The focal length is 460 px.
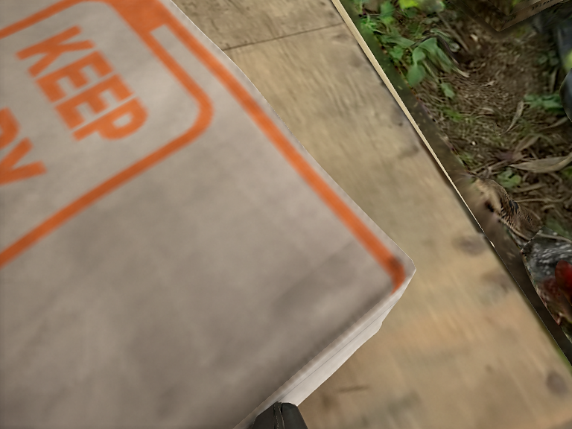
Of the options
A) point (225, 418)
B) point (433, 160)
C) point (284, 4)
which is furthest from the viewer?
point (284, 4)

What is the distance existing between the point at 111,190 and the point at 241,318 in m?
0.039

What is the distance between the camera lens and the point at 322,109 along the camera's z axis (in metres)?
0.255

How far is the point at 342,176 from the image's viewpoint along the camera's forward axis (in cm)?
23.3

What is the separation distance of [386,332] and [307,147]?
102 millimetres

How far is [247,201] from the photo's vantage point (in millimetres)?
95

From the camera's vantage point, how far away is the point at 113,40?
11.8 centimetres

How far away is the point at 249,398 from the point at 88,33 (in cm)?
10.0

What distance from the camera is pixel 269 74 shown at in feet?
0.870

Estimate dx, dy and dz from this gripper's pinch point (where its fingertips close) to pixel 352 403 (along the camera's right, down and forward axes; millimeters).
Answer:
(29, 30, 86)

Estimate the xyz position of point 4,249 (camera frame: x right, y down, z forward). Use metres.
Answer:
(-0.057, 0.007, 0.092)

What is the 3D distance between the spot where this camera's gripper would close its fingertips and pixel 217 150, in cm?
6.1

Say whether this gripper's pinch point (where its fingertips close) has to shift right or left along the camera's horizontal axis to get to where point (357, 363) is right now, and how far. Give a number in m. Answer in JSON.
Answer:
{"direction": "right", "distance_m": 0.032}

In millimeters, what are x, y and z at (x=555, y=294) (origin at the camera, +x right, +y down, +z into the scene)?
(249, 74, 422)

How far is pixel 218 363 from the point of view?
8.3 centimetres

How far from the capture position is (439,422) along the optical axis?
180 mm

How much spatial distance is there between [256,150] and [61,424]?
0.210 ft

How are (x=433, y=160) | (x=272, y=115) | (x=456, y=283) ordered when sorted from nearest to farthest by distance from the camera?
(x=272, y=115)
(x=456, y=283)
(x=433, y=160)

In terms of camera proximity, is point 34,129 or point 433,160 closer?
point 34,129

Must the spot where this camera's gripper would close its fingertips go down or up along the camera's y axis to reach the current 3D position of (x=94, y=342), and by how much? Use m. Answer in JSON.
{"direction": "up", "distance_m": 0.021}

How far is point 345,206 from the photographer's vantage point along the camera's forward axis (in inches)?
3.74

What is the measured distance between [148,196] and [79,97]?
0.036 meters

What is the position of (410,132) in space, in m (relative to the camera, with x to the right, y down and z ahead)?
(0.068, -0.045, 0.250)

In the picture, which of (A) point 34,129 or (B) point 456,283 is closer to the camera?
(A) point 34,129

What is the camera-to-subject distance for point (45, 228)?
93 mm

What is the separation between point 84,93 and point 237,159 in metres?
0.044

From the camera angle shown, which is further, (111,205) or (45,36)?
(45,36)
